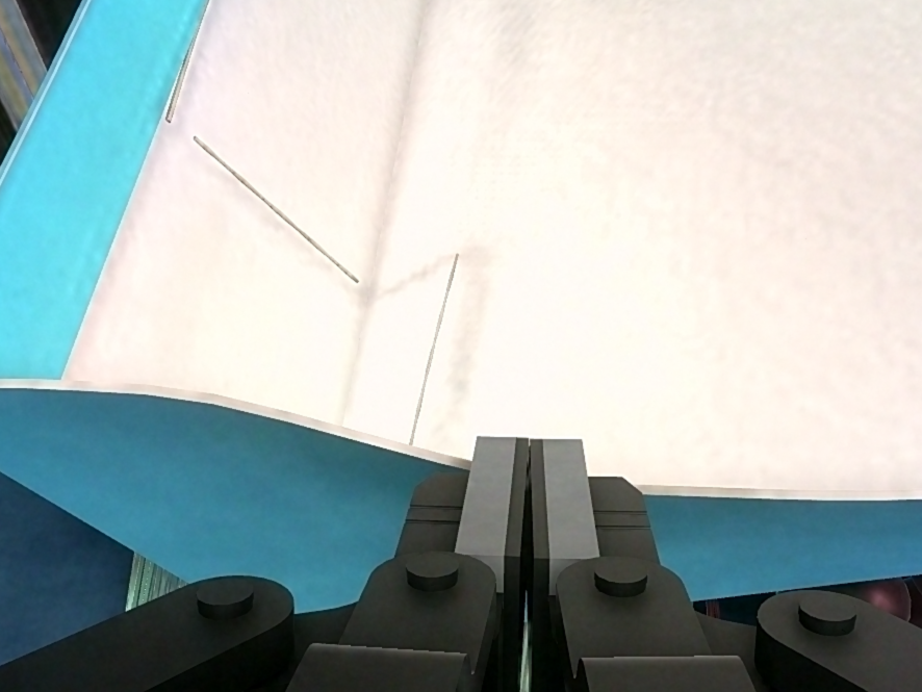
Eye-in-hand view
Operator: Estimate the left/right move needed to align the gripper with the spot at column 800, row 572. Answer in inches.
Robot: 1.7 inches right
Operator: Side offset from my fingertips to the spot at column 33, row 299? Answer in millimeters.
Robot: 82 millimeters left
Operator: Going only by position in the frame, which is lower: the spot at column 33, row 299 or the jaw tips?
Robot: the jaw tips
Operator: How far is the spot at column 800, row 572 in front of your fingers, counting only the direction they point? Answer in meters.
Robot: 0.038 meters
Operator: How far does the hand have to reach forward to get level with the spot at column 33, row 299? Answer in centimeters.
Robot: 5.1 centimeters
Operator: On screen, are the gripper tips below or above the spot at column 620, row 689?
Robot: above
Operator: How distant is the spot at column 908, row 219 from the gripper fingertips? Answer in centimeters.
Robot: 11.2 centimeters
